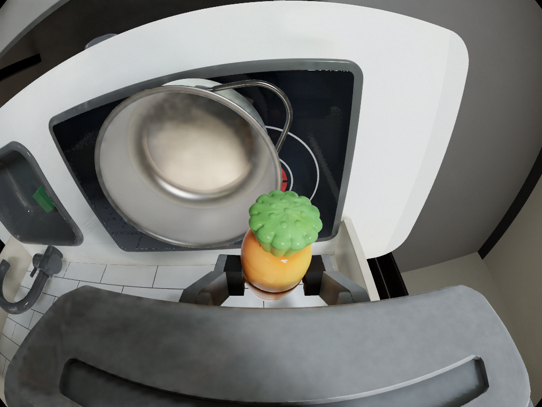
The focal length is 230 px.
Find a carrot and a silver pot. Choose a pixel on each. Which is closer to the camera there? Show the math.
Carrot: at (284, 238), depth ~ 8.6 cm
Silver pot: at (207, 150), depth ~ 17.2 cm
Compare the depths: 8.6 < 17.2
Closer to the camera: carrot
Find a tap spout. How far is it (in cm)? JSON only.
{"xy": [42, 280], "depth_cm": 21.8}
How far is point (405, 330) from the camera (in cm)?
6.3
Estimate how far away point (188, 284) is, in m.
0.265
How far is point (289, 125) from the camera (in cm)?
12.0
